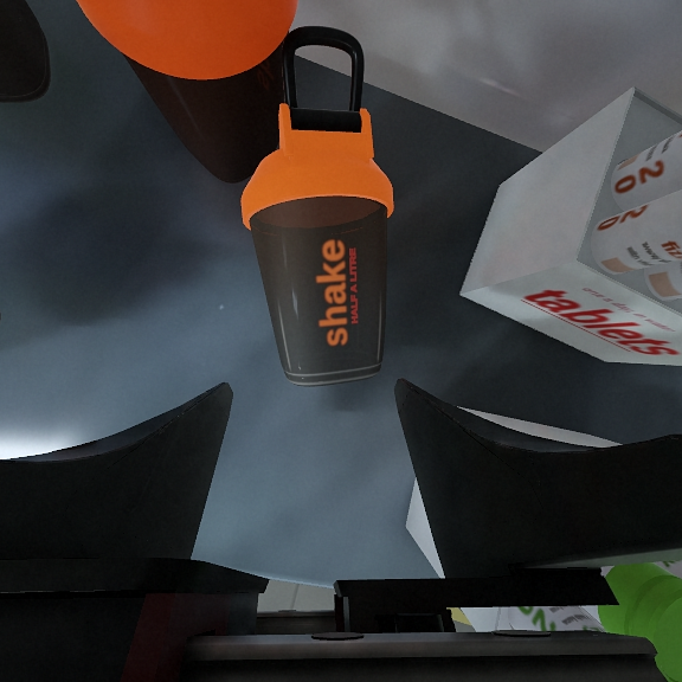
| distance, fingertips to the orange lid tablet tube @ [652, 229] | 0.16 m. |
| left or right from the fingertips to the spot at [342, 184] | Right. |
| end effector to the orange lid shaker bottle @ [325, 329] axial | 0.02 m. |
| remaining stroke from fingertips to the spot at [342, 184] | 0.05 m. |
